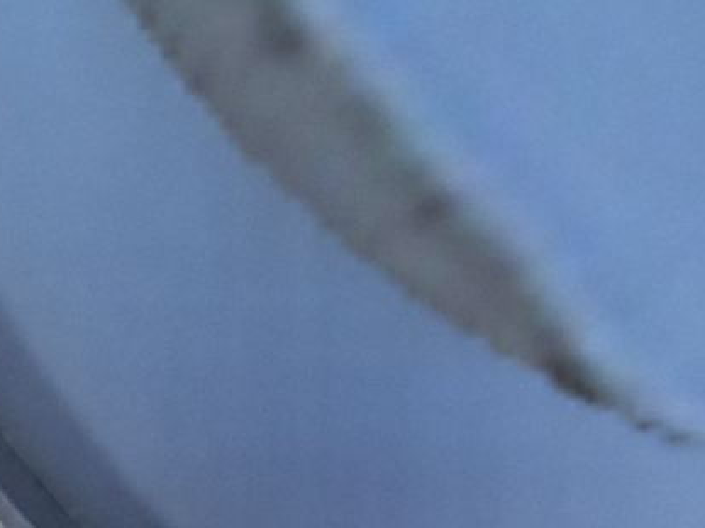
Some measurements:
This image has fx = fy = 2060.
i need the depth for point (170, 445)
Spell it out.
Seventeen centimetres.
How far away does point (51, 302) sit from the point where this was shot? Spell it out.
Eighteen centimetres.
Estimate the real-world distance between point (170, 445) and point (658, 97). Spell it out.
Five centimetres.
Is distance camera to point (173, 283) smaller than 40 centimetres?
Yes.
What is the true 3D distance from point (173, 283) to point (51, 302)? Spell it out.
One centimetre.
